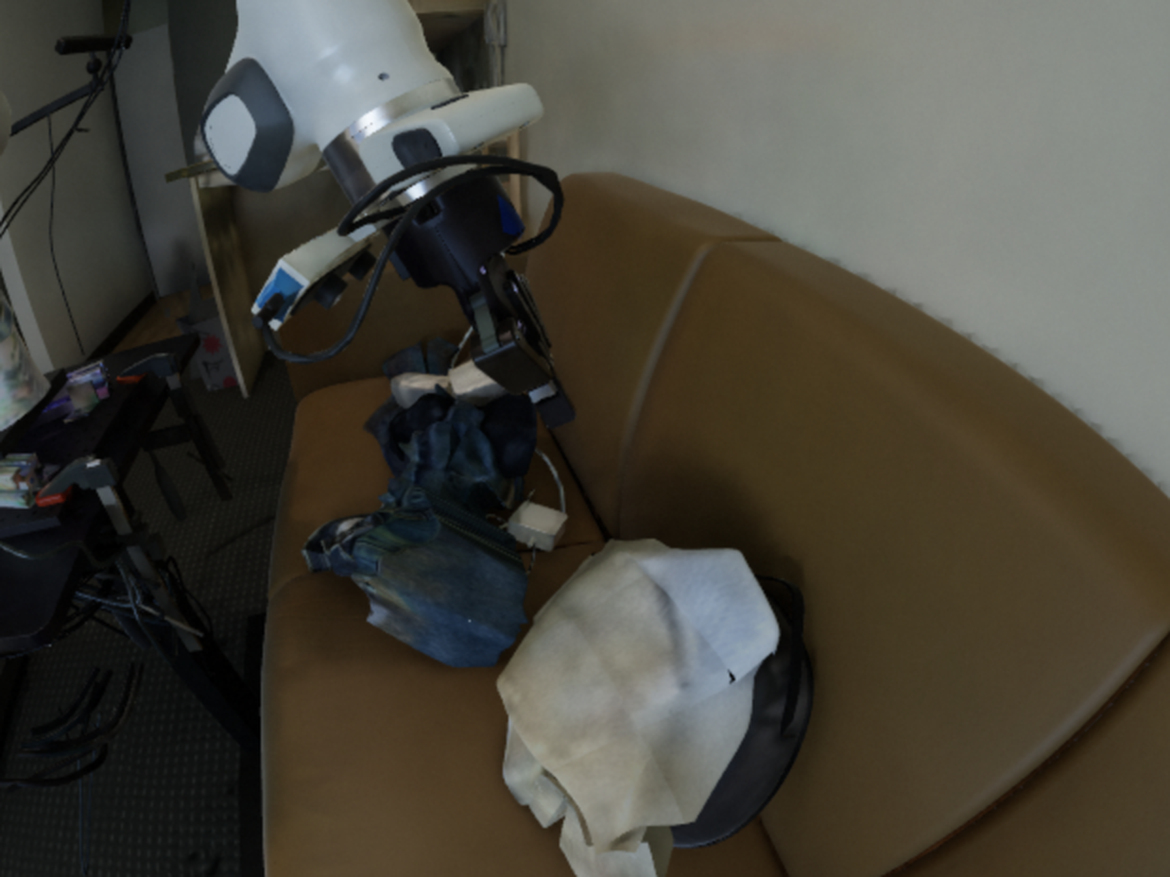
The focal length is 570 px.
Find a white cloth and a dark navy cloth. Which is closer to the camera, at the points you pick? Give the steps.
White cloth: pixel (596, 721), depth ≈ 35.1 cm
Dark navy cloth: pixel (513, 435), depth ≈ 77.9 cm
Compare the depths: 35.1 < 77.9
Closer to the camera: white cloth
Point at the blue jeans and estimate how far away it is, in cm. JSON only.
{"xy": [439, 526], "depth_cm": 61.6}
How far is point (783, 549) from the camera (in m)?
0.447
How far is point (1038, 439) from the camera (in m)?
0.281
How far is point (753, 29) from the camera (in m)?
0.560
